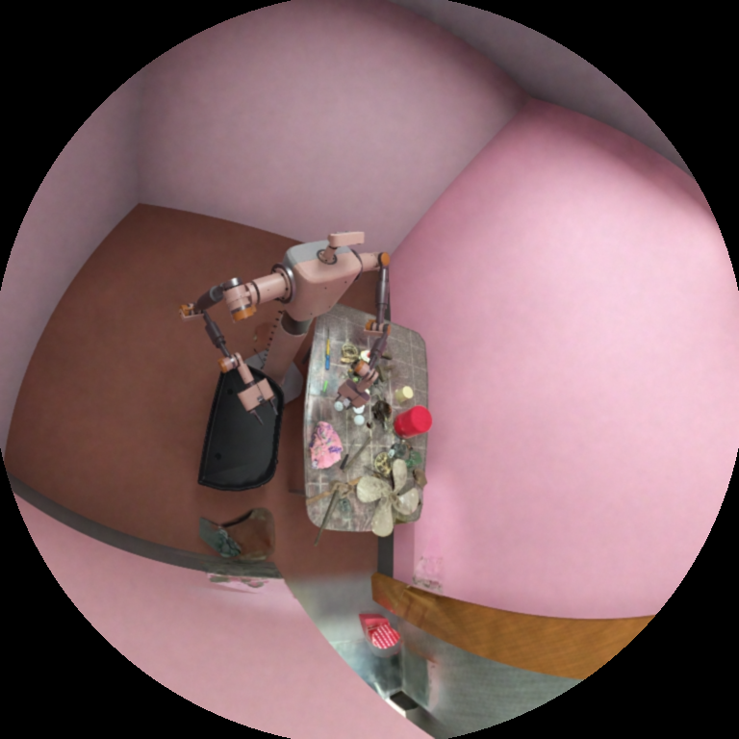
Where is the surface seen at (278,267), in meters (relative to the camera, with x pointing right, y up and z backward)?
(-0.349, 0.389, -0.905)

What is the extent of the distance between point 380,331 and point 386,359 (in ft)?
1.289

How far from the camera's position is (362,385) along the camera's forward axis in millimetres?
1153

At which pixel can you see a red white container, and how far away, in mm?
[381,633], 1322 mm

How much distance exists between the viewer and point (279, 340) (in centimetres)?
139.5

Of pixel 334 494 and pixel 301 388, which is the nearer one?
pixel 334 494

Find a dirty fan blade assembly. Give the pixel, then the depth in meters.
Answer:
(371, 491), 1.227 meters

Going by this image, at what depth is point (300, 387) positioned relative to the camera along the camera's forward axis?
2.079 meters

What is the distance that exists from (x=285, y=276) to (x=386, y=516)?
121.9cm

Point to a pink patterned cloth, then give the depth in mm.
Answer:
[326,448], 1224 mm

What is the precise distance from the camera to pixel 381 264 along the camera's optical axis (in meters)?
1.250

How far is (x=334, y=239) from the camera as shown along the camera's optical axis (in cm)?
81.2

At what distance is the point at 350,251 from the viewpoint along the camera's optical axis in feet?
3.495

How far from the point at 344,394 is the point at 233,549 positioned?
1.322 metres

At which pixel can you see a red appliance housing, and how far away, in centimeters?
[420,420], 137.5 centimeters

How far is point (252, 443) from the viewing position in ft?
4.531

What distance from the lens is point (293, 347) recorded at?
1.452 metres

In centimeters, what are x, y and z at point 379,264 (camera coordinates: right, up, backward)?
(5.2, 54.6, -127.4)

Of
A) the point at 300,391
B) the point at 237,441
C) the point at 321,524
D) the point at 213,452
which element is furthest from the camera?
the point at 300,391

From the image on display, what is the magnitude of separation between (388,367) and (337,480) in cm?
77.2
